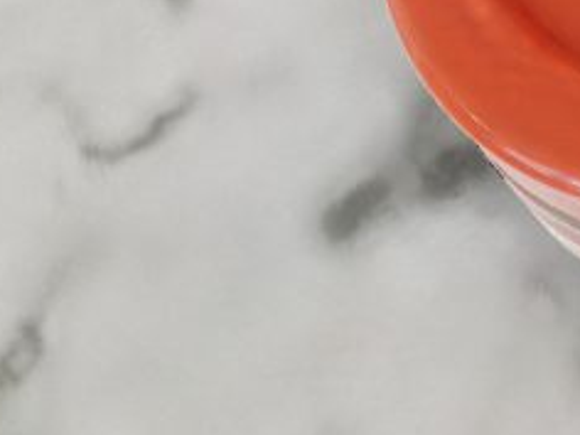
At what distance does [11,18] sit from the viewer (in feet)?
0.483

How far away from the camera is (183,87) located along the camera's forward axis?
13.3 cm

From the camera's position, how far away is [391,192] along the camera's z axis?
11.8 cm

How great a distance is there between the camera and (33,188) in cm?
14.0

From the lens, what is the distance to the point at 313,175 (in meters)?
0.123

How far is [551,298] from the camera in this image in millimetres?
107

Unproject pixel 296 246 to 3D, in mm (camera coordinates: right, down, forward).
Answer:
(1, 4, 122)

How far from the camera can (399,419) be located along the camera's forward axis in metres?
0.112

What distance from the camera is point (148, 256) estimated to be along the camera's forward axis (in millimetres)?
130

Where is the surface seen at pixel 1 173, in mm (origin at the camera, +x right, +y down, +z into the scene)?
(-38, -6, 142)

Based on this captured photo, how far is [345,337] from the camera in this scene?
11.6 centimetres
